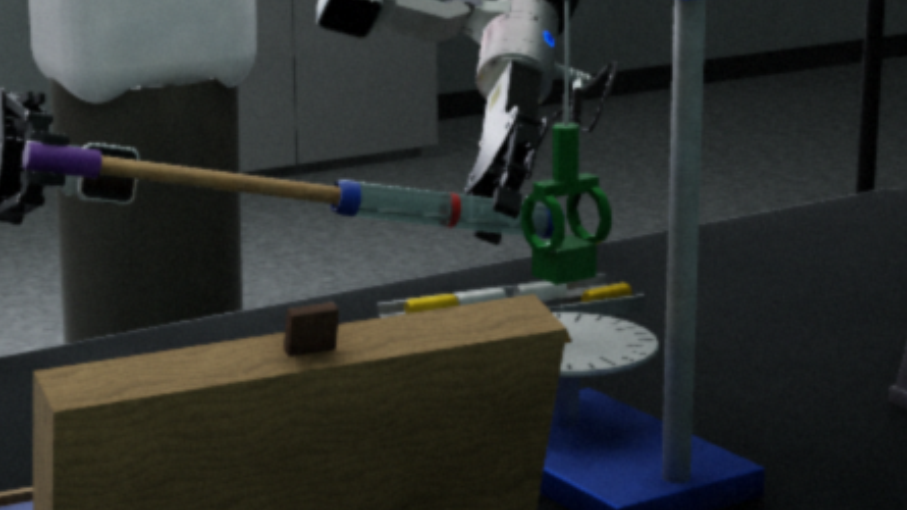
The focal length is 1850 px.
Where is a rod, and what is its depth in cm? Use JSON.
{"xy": [37, 162], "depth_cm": 117.0}
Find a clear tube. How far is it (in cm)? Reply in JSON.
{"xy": [475, 213], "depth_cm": 127.5}
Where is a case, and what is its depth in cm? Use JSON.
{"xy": [382, 488], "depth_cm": 89.7}
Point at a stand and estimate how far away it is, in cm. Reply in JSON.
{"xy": [600, 439], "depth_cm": 111.4}
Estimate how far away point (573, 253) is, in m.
1.107
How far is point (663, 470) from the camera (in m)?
1.051
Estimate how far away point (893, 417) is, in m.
1.191
